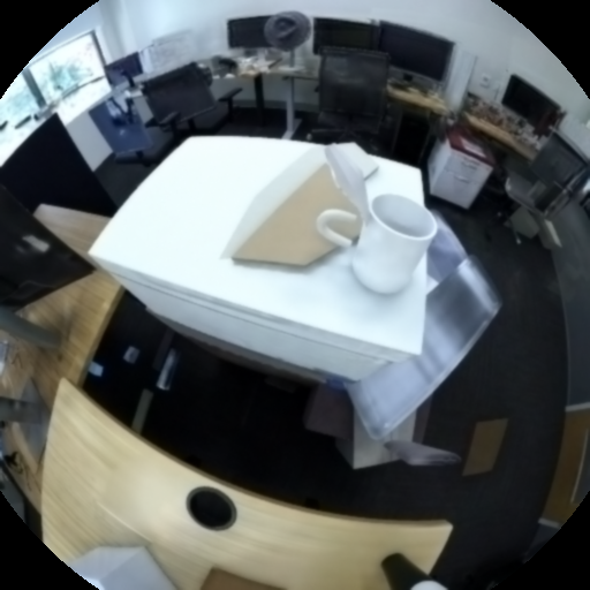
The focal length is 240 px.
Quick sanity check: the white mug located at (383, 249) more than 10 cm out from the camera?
yes

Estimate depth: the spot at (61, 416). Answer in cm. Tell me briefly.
The spot at (61, 416) sits about 32.6 cm away.

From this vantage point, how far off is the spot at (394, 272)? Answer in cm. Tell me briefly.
22.0 cm or so.

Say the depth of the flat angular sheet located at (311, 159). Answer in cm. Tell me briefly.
I'd estimate 35.3 cm.

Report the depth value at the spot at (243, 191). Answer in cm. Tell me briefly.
Its depth is about 33.0 cm.

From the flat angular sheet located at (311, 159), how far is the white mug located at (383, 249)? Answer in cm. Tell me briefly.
Around 23.9 cm.

